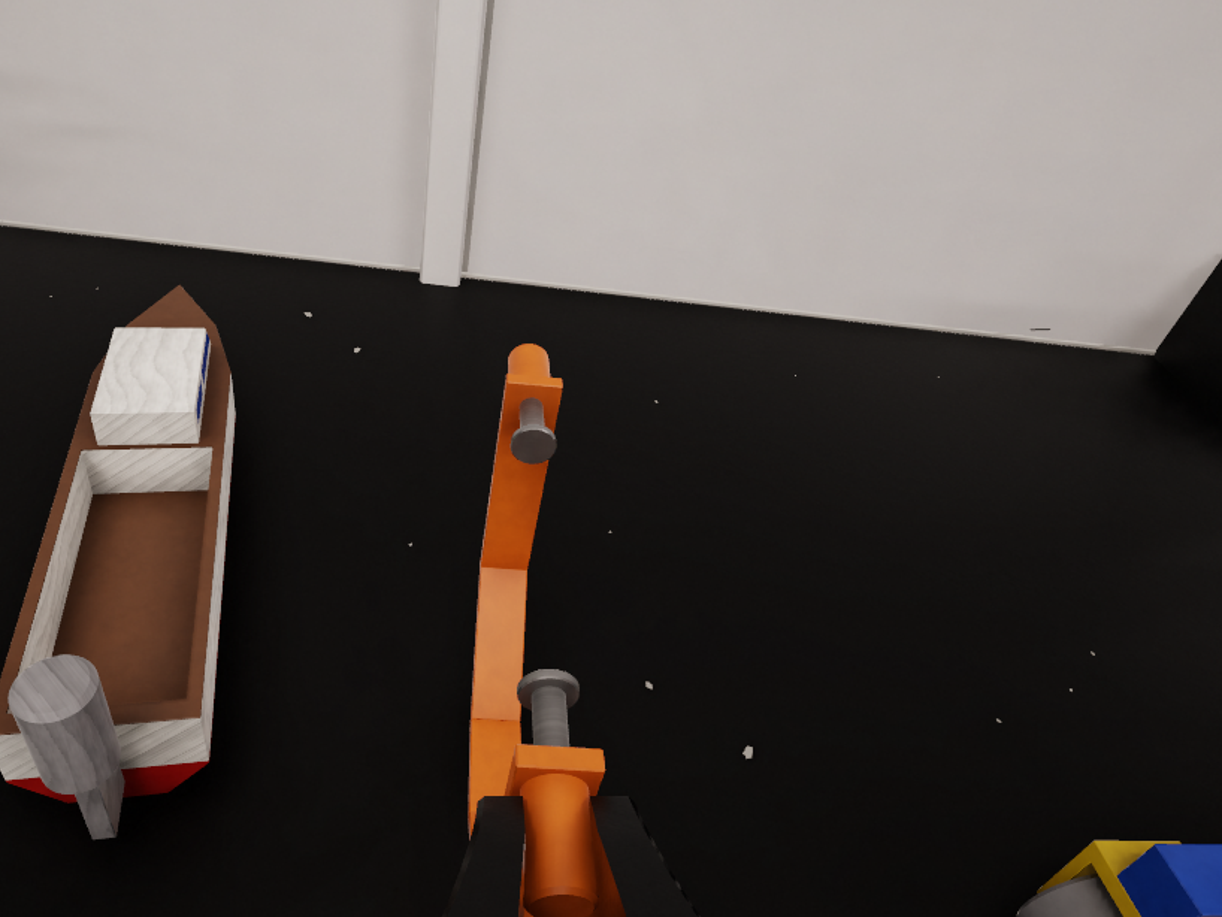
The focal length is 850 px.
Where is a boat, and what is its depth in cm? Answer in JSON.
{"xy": [76, 681], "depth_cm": 18.7}
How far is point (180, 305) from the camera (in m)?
0.377
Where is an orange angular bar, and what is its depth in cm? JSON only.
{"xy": [549, 808], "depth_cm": 12.8}
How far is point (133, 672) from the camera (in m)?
0.256
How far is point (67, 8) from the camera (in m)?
0.417
